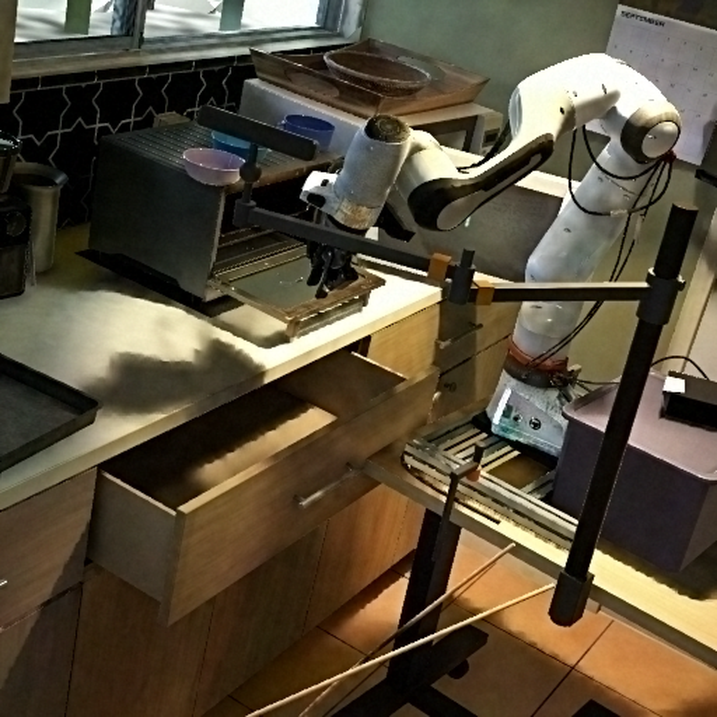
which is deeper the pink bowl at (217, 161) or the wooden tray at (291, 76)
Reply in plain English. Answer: The wooden tray, I'd say.
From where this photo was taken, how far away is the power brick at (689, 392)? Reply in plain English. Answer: Approximately 2.25 m.
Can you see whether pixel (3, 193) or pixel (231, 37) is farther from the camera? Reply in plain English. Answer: That's pixel (231, 37).
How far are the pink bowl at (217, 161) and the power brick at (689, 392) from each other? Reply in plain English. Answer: Roughly 0.96 m in a straight line.
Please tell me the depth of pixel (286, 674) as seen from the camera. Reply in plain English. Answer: Looks like 2.92 m.
